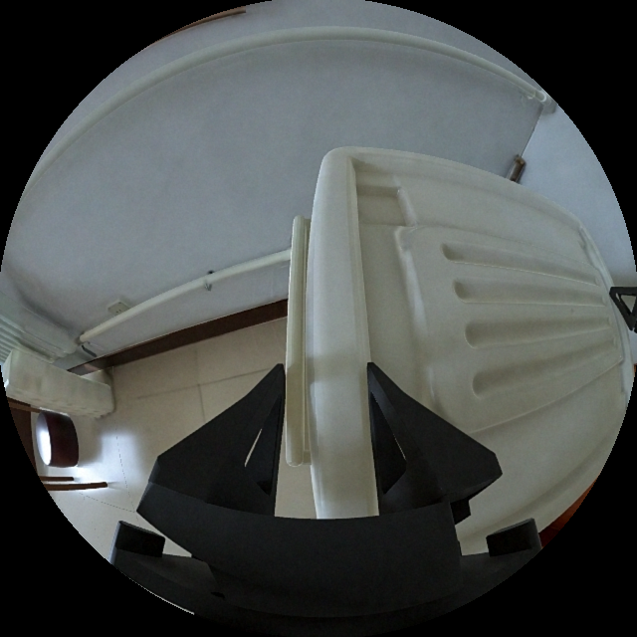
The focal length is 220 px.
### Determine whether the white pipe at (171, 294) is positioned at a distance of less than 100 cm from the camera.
Yes.

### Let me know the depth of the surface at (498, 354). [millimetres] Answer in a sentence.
Measured from the camera, the surface at (498, 354) is 107 mm away.

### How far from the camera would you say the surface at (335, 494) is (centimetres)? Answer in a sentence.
The range from the camera to the surface at (335, 494) is 8.1 cm.

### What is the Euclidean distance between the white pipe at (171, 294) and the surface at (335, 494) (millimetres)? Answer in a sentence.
The vector from the white pipe at (171, 294) to the surface at (335, 494) has a length of 585 mm.

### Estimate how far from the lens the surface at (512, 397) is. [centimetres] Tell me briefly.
The surface at (512, 397) is at a depth of 9.6 cm.

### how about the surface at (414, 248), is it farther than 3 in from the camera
Yes.

